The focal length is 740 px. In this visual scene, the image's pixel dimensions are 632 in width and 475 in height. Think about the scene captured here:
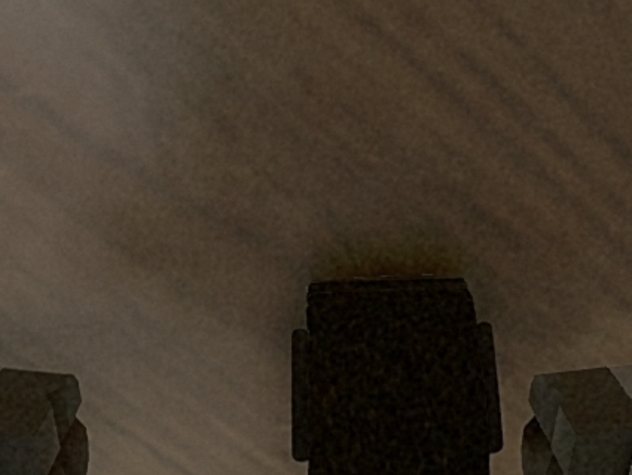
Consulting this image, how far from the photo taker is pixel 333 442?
9.5 cm

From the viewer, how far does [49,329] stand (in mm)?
121

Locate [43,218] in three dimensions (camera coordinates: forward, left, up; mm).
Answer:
(114, 44, 2)

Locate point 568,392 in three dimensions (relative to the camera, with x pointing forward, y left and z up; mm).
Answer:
(88, -31, -20)

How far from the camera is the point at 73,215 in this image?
0.373ft

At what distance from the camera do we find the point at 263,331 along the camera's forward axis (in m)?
0.121

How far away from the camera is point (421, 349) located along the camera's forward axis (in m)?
0.101

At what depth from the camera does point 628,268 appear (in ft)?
0.387

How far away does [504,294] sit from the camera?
11.9 cm

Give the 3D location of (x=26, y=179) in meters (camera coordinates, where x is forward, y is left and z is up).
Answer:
(0.111, 0.046, 0.008)

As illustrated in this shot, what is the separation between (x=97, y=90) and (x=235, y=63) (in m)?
0.022

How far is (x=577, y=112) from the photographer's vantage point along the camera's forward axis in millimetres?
108

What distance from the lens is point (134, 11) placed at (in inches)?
4.02
